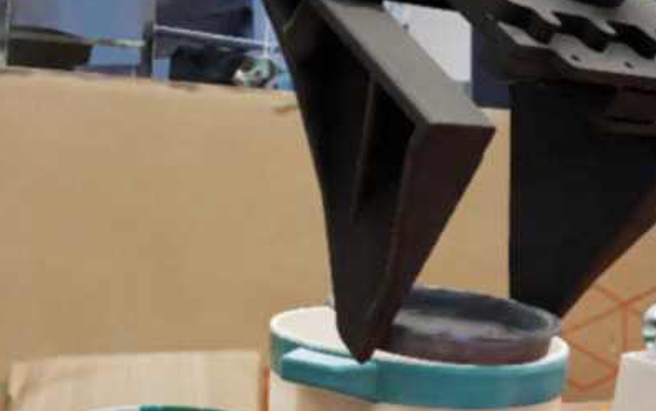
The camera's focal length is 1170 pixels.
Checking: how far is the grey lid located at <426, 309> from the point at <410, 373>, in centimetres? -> 7.7 centimeters.
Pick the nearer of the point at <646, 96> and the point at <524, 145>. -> The point at <646, 96>.
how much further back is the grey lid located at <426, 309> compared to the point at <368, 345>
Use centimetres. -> 6.0 centimeters.
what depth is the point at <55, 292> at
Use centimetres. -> 55.9 centimeters.
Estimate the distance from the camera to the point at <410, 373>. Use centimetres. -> 43.1 centimeters.
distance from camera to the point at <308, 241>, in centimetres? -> 62.5 centimeters.
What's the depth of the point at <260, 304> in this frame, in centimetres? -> 60.8 centimeters.
